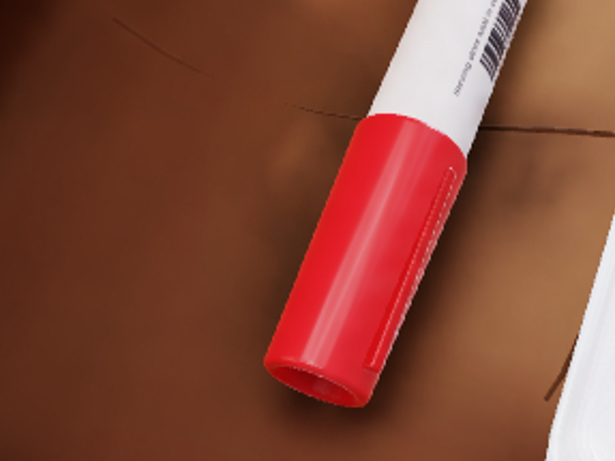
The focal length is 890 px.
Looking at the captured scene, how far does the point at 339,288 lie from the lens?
0.110 m

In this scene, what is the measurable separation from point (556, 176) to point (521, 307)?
2.2 cm

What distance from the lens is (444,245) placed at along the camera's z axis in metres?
0.129

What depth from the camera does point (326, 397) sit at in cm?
11.7

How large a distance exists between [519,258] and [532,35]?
39mm

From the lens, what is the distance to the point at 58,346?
127 millimetres

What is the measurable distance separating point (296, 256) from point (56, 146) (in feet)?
0.131

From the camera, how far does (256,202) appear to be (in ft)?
0.441

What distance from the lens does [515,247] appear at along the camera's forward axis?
128mm

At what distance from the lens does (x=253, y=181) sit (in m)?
0.136

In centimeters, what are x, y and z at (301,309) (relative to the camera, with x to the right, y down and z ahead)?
(-0.1, 1.0, 11.1)

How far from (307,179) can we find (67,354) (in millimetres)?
42

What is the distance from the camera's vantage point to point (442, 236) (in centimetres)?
12.9

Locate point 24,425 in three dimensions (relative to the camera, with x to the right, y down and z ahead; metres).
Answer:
(-0.037, 0.026, 0.123)

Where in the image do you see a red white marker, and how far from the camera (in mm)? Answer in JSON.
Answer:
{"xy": [468, 48], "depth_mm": 125}
